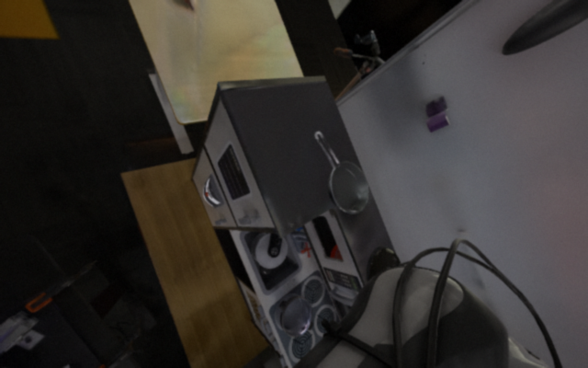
Looking at the small purple block at <443, 121> and the spot at pixel <458, 352>, the camera sits closer to the spot at pixel <458, 352>.
Seen from the camera, the spot at pixel <253, 306> lies at a depth of one hundred two centimetres.
Along the camera's viewing axis, the appliance at <220, 128> is forty-four centimetres out.
Between the grey pot at <293, 310> and the frying pan at <353, 188>, the one that comes first in depth is the frying pan.
The camera depth at the fridge door at <207, 194> is sixty-nine centimetres.
